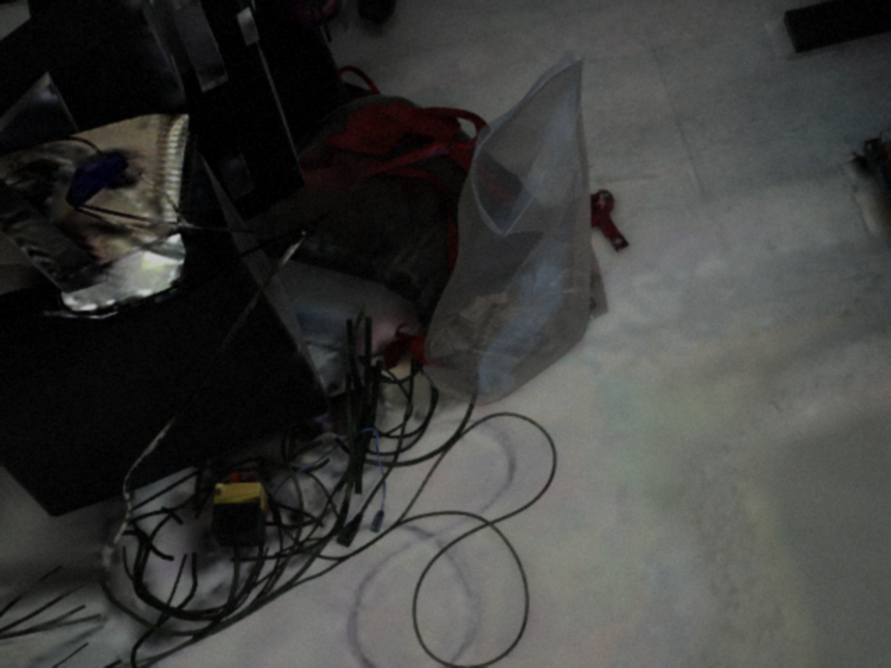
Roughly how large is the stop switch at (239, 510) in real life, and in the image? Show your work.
True size: about 10.6 cm
Edge pixels: (237, 545), (242, 471)
Apparent size = sqrt((242 - 237)^2 + (545 - 471)^2) = 74 px
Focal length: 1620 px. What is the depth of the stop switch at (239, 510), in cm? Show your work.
Depth = focal length * true size / apparent size = 1620 * 10.6 / 74 = 232.1 cm
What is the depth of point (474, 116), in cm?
243.1
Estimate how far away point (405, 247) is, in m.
2.423
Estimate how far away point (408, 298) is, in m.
2.446
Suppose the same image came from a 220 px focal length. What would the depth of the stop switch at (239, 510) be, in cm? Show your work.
Depth = focal length * true size / apparent size = 220 * 10.6 / 74 = 31.5 cm
